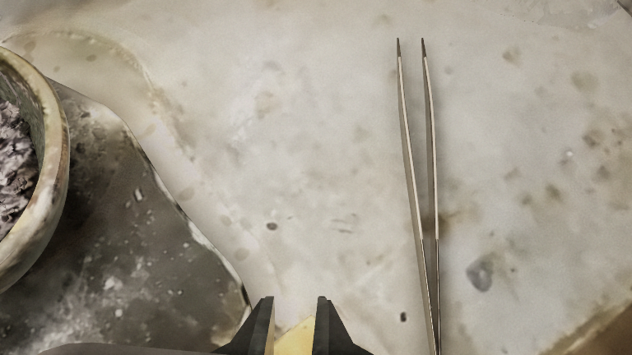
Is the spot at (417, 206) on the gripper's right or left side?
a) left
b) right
b
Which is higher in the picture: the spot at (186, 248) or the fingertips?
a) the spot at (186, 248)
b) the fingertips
a
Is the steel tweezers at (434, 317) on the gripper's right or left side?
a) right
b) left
a
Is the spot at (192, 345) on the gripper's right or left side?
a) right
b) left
b
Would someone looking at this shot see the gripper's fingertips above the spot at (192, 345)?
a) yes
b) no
a
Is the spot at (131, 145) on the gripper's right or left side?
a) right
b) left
b
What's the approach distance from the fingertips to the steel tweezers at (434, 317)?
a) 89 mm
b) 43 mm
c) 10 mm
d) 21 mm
b
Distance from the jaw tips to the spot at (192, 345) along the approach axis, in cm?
1.6 cm
